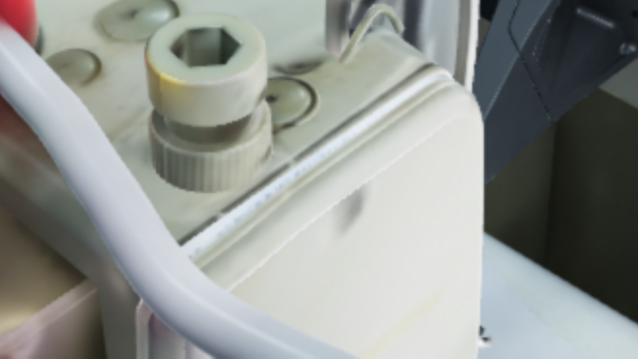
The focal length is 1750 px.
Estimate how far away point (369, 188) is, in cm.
29.6
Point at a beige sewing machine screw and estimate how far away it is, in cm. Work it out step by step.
Position in the image: (211, 51)
Edges: (205, 11), (205, 143)
Apparent span = 143 − 11 = 132 px
True span ≈ 2.2 cm
Distance from the camera = focal length × true span / apparent span = 1750 × 2.2 / 132 = 29.2 cm
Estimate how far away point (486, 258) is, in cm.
58.5
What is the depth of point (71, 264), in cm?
28.8
